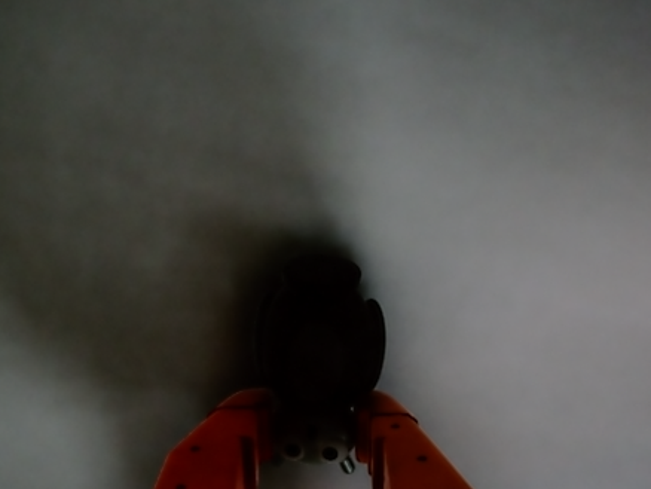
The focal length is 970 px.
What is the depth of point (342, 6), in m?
0.15
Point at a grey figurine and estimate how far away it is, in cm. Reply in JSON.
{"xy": [330, 336], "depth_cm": 16.1}
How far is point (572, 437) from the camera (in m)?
0.19
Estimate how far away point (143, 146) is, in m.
0.16
